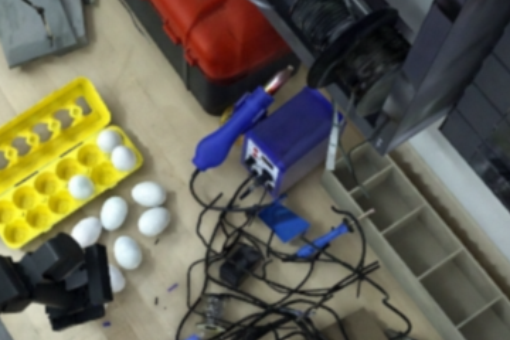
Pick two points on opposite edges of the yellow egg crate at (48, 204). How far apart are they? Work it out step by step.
Actual size ≈ 20.3 cm
Edges: (17, 116), (78, 208)
Size in the image = √((78 - 17)² + (208 - 116)²) = 110 px
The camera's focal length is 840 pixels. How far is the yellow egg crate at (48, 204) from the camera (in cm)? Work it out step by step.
Depth = focal length × actual size / size in the image = 840 × 20.3 / 110 = 155.0 cm
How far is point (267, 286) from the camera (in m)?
1.500
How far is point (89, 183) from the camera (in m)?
1.517
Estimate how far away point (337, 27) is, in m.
1.128
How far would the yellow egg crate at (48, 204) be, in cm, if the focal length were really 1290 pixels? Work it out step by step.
Depth = focal length × actual size / size in the image = 1290 × 20.3 / 110 = 238.1 cm
